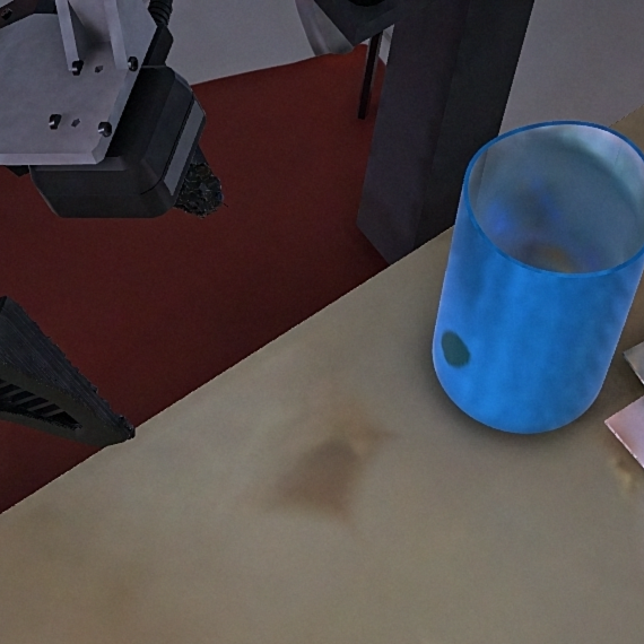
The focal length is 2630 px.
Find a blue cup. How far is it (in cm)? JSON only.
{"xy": [520, 320], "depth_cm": 90.5}
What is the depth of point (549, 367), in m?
0.932
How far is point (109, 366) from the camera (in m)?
1.328
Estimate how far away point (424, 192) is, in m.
1.268
